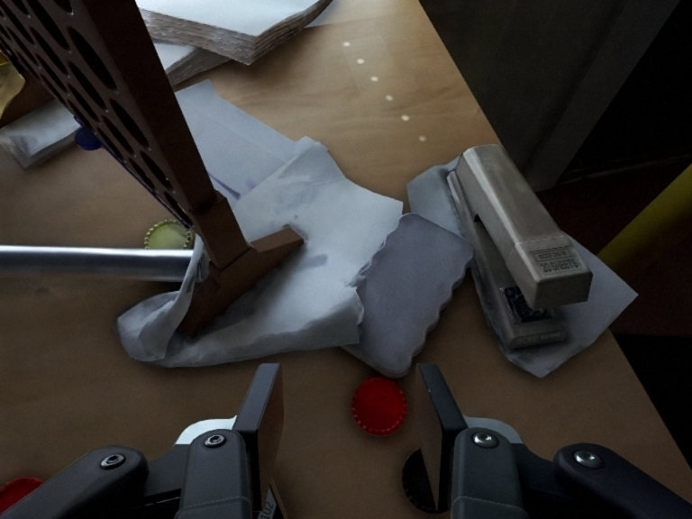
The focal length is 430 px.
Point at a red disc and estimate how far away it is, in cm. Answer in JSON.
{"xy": [376, 414], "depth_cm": 24.9}
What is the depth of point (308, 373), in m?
0.27
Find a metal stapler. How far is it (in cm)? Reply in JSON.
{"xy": [500, 234], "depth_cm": 26.4}
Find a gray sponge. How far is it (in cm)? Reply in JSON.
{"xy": [413, 291], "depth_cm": 27.2}
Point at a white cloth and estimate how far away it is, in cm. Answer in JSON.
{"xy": [286, 300], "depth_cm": 27.6}
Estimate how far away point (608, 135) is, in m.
1.16
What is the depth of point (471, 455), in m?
0.09
